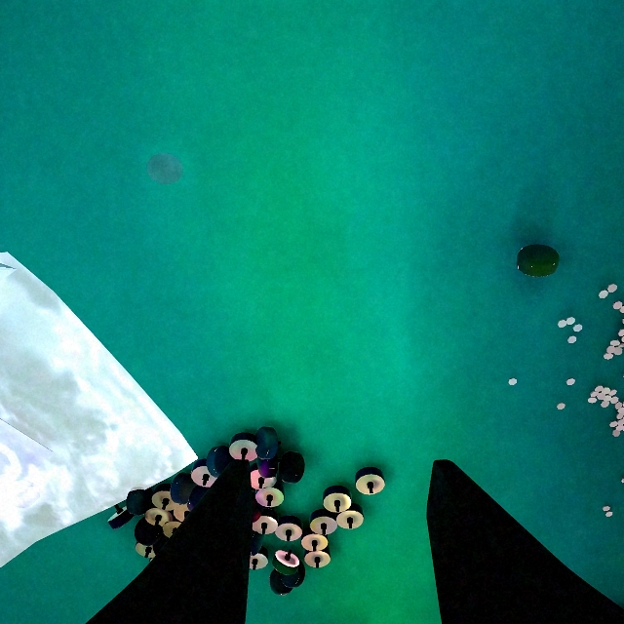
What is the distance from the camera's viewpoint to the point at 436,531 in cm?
8.9

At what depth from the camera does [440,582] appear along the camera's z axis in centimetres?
8.6

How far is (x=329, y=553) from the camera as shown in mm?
165

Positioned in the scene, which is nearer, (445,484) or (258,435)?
(445,484)

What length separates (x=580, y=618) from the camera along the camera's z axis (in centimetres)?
5.1

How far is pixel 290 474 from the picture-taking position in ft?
0.471

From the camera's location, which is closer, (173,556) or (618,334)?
(173,556)

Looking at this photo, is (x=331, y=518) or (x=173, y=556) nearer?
(x=173, y=556)

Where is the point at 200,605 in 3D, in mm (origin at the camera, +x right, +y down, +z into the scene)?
(-12, 32, 56)

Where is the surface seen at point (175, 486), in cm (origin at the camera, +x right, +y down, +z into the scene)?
(-3.9, 4.9, 14.7)

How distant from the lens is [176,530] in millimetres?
67

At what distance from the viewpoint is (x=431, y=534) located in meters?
0.093

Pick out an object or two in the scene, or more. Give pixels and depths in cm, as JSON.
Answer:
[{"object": "small round disc", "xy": [284, 560], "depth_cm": 16.6}]

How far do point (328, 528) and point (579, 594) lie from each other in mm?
114

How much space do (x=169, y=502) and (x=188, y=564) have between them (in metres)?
0.102

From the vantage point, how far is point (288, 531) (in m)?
0.159

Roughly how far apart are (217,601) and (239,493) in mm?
16

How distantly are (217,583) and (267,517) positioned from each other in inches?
3.81
